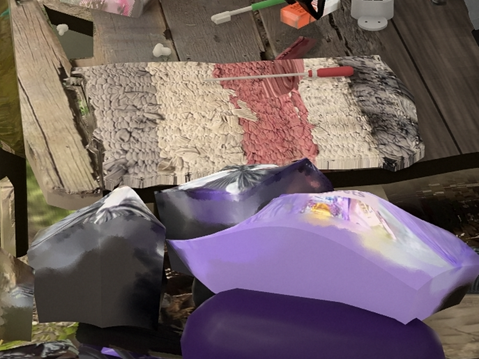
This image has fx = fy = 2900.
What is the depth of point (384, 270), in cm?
370.9
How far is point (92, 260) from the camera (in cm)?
391.0
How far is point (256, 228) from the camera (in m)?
3.778
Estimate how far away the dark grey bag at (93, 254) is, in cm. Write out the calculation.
Physical size ~ 18.3 cm
Edge pixels: (27, 250), (163, 259)
Apparent size = sqrt((163 - 27)**2 + (259 - 250)**2) = 136 px
Distance = focal length * physical size / apparent size = 2900 * 18.3 / 136 = 390.2 cm
